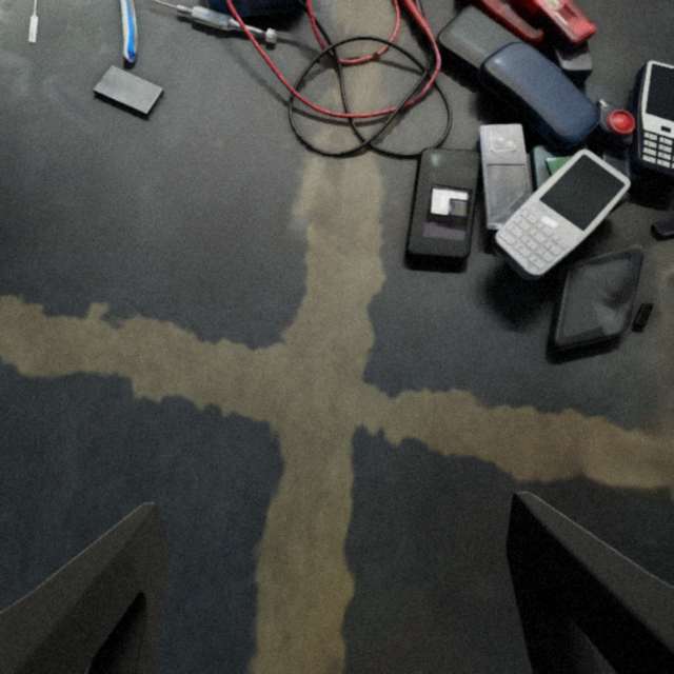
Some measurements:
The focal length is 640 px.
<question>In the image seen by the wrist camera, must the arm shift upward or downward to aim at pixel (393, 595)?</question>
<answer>Needs to go down.</answer>
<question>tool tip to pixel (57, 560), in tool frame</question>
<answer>0.199 m left, 0.276 m down and 0.265 m forward, gripper frame.</answer>
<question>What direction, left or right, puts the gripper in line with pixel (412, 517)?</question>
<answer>For pixel (412, 517), it's right.</answer>
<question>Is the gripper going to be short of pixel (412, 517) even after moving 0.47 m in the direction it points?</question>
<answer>no</answer>
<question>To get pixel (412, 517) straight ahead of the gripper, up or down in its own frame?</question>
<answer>For pointing at pixel (412, 517), the required vertical shift in the tool frame is down.</answer>
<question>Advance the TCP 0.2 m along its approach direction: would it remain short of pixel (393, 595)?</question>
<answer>yes</answer>
